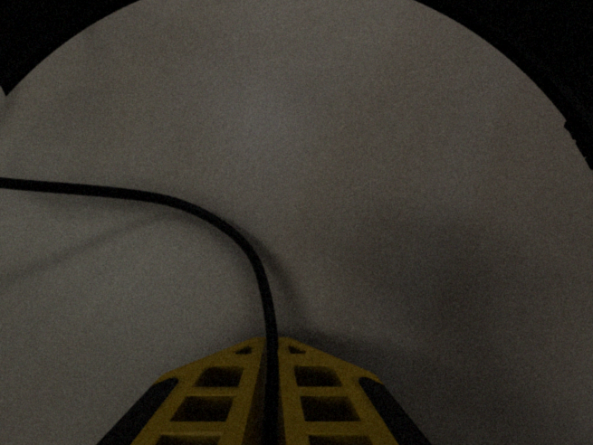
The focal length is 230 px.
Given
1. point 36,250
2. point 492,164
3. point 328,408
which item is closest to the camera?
point 328,408

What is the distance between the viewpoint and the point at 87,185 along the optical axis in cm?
8.3

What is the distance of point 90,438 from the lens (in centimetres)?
8.3

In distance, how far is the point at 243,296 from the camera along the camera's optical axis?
9.8 centimetres

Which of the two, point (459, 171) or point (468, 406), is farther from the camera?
point (459, 171)

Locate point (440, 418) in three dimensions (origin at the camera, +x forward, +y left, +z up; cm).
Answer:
(9.6, -5.3, -7.3)

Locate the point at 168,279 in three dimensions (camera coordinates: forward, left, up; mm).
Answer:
(97, 57, -24)

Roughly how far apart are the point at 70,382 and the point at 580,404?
0.198m

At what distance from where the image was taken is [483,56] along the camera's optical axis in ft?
0.446

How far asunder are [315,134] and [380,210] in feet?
0.163

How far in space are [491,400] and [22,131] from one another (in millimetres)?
245

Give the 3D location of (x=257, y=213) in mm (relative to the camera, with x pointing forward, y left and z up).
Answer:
(106, 19, 5)

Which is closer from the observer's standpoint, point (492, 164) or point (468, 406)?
point (468, 406)

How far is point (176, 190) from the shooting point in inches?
4.14

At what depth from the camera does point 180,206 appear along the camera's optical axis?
9.8 centimetres

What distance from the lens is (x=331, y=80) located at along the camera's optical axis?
4.93 inches

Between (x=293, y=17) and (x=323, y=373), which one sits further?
(x=293, y=17)

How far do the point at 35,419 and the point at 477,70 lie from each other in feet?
0.853

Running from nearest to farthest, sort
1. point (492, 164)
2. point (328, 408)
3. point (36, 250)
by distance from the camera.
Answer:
point (328, 408), point (36, 250), point (492, 164)

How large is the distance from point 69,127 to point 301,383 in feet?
0.519

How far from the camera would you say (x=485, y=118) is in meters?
0.127

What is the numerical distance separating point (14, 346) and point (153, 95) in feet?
0.423

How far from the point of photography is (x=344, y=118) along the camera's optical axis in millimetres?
121
